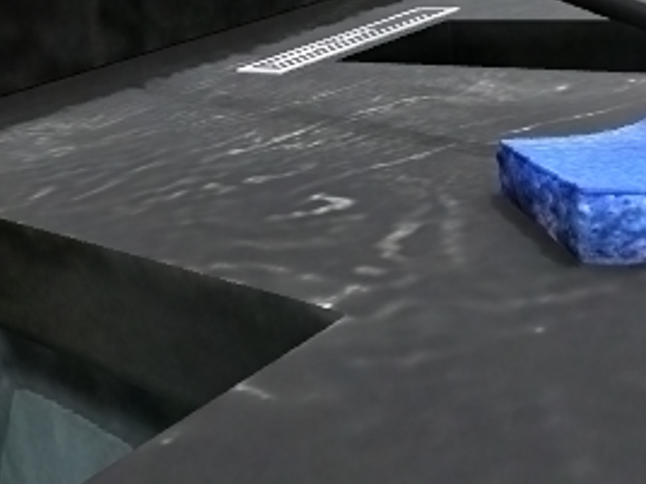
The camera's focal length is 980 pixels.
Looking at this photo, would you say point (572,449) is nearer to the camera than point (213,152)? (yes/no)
Yes
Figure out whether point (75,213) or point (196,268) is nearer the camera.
Point (196,268)
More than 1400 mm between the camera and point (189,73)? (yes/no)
No
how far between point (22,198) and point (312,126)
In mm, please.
138 mm
